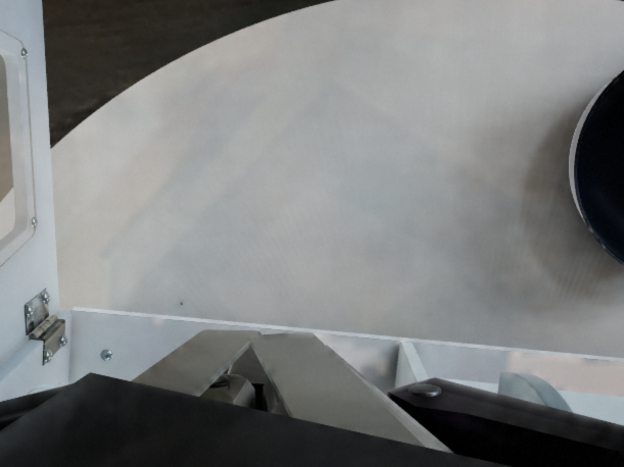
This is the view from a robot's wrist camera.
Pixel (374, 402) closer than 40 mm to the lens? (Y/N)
N
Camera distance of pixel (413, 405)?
110 mm
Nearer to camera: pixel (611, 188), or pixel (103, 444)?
pixel (103, 444)
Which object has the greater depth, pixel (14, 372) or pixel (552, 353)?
pixel (552, 353)
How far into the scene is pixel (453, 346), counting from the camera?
572 mm
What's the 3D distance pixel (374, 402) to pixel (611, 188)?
593 mm
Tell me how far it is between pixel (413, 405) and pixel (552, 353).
499 mm
